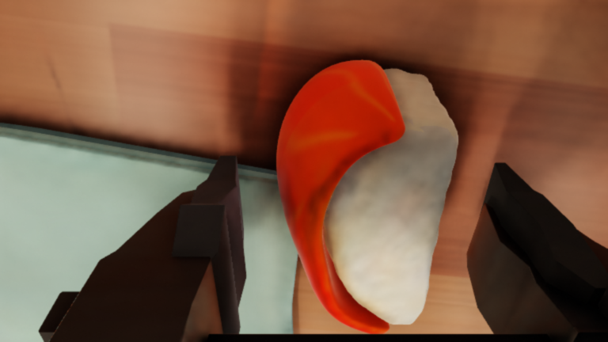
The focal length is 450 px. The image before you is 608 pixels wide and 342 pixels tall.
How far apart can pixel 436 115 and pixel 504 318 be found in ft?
0.129

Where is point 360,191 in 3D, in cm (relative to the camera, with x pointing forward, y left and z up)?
(7.7, -1.0, -0.3)

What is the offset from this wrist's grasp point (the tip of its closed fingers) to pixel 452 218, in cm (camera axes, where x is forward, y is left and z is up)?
(1.5, -2.6, -0.6)

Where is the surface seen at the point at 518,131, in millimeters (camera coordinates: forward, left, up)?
(99, -48, 9)

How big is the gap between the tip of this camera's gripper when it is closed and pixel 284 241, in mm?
24

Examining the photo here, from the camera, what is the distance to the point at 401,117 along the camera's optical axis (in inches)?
2.79

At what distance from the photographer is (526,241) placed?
7.6 centimetres

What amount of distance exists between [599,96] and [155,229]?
9.3cm

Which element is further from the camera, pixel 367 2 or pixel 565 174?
pixel 565 174

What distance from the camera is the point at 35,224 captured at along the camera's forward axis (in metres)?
0.108

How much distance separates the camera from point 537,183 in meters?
0.107

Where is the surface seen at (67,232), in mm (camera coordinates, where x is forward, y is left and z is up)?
(110, 58, -15)

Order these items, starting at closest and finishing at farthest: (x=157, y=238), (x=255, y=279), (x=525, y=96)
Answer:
(x=157, y=238) < (x=525, y=96) < (x=255, y=279)

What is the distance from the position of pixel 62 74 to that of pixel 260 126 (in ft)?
0.138

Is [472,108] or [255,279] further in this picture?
[255,279]

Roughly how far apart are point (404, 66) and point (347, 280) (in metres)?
0.045

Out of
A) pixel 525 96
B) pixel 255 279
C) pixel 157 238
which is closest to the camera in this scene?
pixel 157 238

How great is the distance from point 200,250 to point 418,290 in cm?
4.8

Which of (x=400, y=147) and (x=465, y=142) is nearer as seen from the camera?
(x=400, y=147)

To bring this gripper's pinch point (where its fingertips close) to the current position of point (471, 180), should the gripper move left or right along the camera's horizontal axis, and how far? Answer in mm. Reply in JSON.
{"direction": "right", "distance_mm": 29}

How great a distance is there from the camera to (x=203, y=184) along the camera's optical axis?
8.3 cm

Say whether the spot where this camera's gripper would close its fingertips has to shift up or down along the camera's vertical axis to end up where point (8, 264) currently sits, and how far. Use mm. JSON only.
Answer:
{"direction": "down", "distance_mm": 18}

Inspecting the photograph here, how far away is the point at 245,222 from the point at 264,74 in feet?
0.119

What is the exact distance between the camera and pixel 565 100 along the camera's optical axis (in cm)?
9.5

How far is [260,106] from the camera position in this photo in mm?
96

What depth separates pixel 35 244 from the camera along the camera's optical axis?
112mm

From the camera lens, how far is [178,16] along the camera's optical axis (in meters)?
0.085
